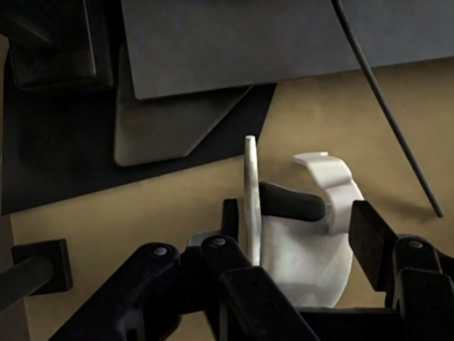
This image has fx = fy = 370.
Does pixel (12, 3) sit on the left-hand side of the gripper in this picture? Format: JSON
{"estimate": true}

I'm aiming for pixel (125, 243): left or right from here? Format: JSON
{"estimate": "left"}

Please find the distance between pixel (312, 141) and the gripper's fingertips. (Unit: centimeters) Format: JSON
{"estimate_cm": 26.7}

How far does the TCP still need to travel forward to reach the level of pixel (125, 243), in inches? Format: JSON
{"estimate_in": 8.9}

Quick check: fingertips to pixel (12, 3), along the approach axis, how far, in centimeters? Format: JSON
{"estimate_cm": 13.7}

